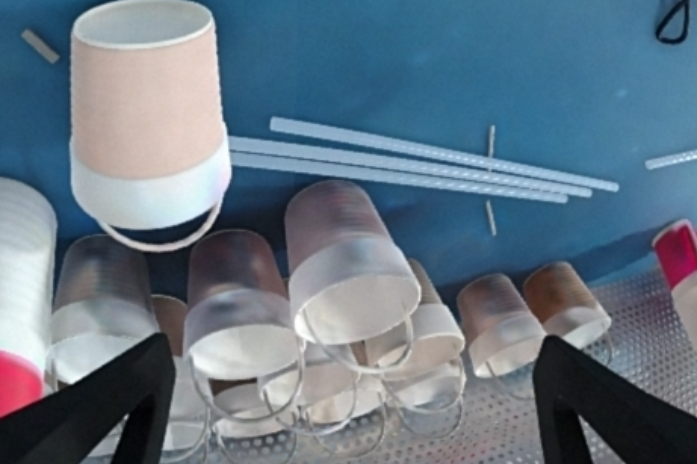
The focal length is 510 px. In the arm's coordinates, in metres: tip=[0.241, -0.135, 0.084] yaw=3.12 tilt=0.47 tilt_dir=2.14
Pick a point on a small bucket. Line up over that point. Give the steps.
Small bucket: at (257, 315)
Going straight down, the gripper lands at: (260, 21)
Gap right in the image ≈ -0.027 m
Gap up in the image ≈ -0.131 m
Image right, in the arm's axes = (cos(yaw), sin(yaw)) = (cos(3.12), sin(3.12)) = (-1.000, 0.022)
Image up, in the arm's axes = (-sin(yaw), cos(yaw)) = (-0.022, -1.000)
Move = gap right × image right + gap up × image up = -0.027 × (-1.000, 0.022) + (-0.131) × (-0.022, -1.000) = (0.030, 0.130) m
Goal = tip + move = (0.241, -0.135) + (0.030, 0.130) = (0.271, -0.005) m
Distance to move = √(0.030² + 0.130²) = 0.133 m
Lined up before the move (within 0.02 m)? 0.133 ≥ 0.02, so no
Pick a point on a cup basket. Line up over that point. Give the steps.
Cup basket: at (129, 144)
Going straight down, the gripper lands at: (260, 21)
Gap right in the image ≈ -0.059 m
Gap up in the image ≈ -0.006 m
Image right, in the arm's axes = (cos(yaw), sin(yaw)) = (cos(3.12), sin(3.12)) = (-1.000, 0.022)
Image up, in the arm's axes = (-sin(yaw), cos(yaw)) = (-0.022, -1.000)
Move = gap right × image right + gap up × image up = -0.059 × (-1.000, 0.022) + (-0.006) × (-0.022, -1.000) = (0.059, 0.005) m
Goal = tip + move = (0.241, -0.135) + (0.059, 0.005) = (0.300, -0.130) m
Distance to move = √(0.059² + 0.005²) = 0.059 m
Lined up before the move (within 0.02 m)? 0.059 ≥ 0.02, so no
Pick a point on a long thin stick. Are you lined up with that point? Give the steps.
Long thin stick: at (248, 145)
Going straight down, the gripper lands at: (260, 21)
Gap right in the image ≈ -0.015 m
Gap up in the image ≈ -0.067 m
Image right, in the arm's axes = (cos(yaw), sin(yaw)) = (cos(3.12), sin(3.12)) = (-1.000, 0.022)
Image up, in the arm's axes = (-sin(yaw), cos(yaw)) = (-0.022, -1.000)
Move = gap right × image right + gap up × image up = -0.015 × (-1.000, 0.022) + (-0.067) × (-0.022, -1.000) = (0.016, 0.067) m
Goal = tip + move = (0.241, -0.135) + (0.016, 0.067) = (0.257, -0.068) m
Distance to move = √(0.016² + 0.067²) = 0.069 m
Lined up (within 0.02 m)? 0.069 ≥ 0.02, so no
